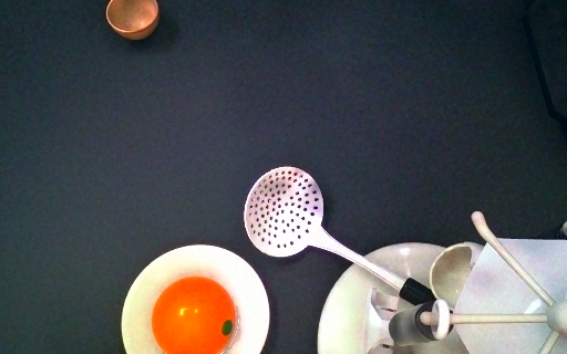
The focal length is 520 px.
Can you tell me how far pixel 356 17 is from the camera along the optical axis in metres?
0.450

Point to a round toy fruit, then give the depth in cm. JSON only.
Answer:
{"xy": [203, 309], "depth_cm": 33.7}

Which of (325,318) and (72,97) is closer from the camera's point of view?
(325,318)

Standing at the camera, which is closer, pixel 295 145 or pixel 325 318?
pixel 325 318

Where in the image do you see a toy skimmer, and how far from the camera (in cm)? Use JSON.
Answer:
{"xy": [316, 238], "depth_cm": 37.3}

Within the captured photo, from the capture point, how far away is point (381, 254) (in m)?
0.365

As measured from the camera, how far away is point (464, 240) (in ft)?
1.249

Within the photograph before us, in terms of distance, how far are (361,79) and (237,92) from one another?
102mm

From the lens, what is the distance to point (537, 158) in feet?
1.320

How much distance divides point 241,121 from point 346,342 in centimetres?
18.5

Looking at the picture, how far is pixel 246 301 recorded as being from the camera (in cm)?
36.1

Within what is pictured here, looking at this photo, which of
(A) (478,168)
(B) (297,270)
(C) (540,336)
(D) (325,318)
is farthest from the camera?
(A) (478,168)

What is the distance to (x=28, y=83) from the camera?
0.431 m

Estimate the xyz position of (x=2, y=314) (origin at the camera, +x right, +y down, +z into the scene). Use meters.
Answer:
(-0.196, 0.096, 0.366)

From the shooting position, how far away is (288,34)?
44.4 cm

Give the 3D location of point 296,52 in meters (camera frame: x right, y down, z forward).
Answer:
(0.011, -0.104, 0.438)

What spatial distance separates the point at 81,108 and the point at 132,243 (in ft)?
0.402

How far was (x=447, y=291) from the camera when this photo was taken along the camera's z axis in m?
0.338

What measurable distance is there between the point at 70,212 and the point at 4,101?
0.380 ft
